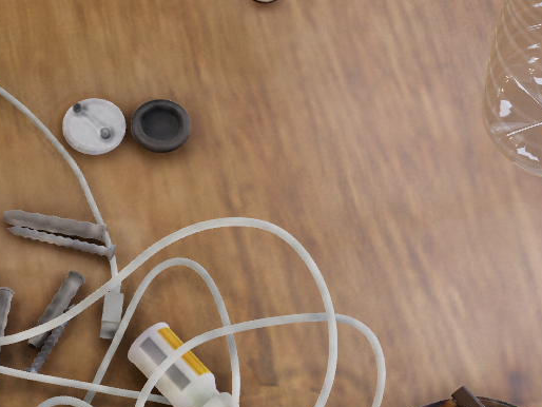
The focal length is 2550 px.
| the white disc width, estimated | 27 millimeters |
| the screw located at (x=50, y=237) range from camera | 1055 millimeters |
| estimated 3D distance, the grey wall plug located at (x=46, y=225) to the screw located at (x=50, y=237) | 6 millimeters |
